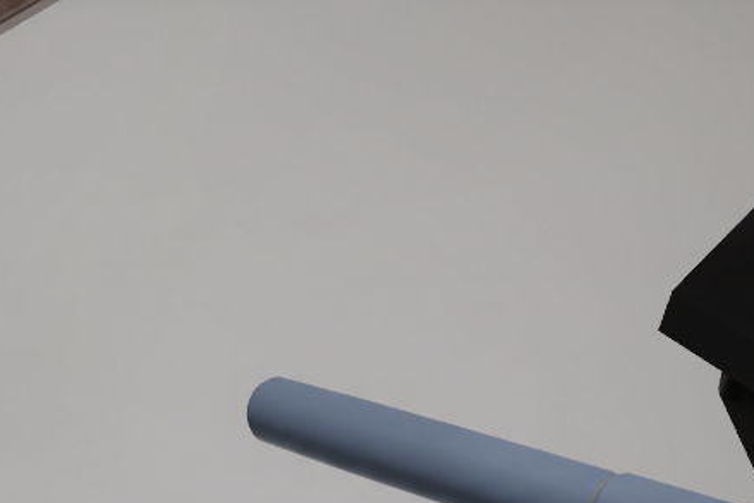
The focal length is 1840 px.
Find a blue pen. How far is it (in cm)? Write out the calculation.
Position in the image: (323, 424)
Edges: (414, 494), (439, 420)
Span in the image = sqrt((439 - 414)^2 + (494 - 420)^2) = 78 px
True span ≈ 1.3 cm
Depth = focal length * true span / span in the image = 1840 * 1.3 / 78 = 30.7 cm
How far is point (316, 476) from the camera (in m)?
0.407
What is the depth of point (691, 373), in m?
0.416
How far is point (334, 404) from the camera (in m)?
0.320
